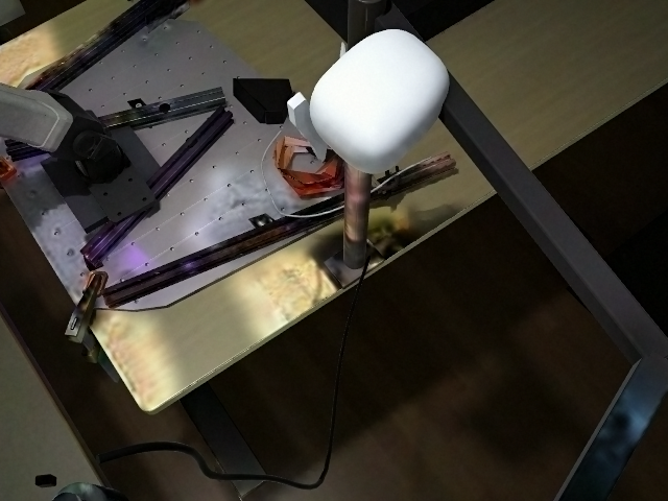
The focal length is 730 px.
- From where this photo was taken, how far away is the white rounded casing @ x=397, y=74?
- It's roughly 0.52 m from the lens.
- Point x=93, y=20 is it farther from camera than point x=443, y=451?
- no
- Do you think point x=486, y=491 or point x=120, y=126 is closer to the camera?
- Pretty sure it's point x=120, y=126.
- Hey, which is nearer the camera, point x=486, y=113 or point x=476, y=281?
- The closer one is point x=486, y=113.
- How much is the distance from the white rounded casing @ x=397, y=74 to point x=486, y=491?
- Somewhere around 1.40 m.
